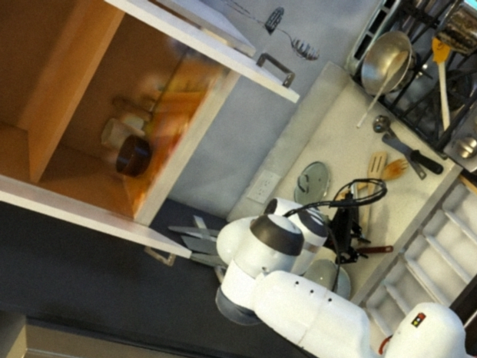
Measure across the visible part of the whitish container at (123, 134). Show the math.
True size ~ 8.5 cm
Edges: (117, 150), (128, 124)
Size in the image = sqrt((128 - 117)**2 + (150 - 124)**2) = 28 px
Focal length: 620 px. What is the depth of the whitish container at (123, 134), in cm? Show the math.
Depth = focal length * true size / size in the image = 620 * 8.5 / 28 = 188.2 cm
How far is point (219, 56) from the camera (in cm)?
126.5
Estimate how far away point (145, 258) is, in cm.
171.7
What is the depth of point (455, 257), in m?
1.751
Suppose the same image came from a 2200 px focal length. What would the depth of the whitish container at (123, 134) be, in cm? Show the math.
Depth = focal length * true size / size in the image = 2200 * 8.5 / 28 = 667.9 cm
